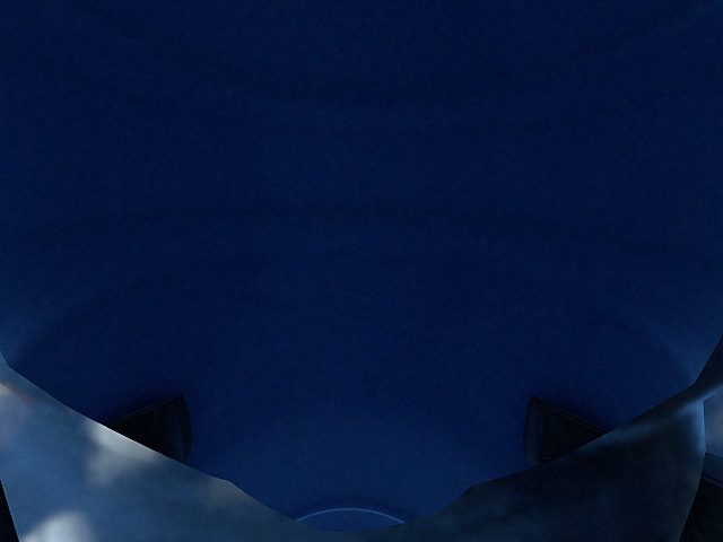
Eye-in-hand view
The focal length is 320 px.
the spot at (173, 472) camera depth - 1.5cm
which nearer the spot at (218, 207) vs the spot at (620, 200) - the spot at (620, 200)
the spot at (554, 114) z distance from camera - 6.1cm
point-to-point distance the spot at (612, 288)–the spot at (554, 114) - 3.5cm
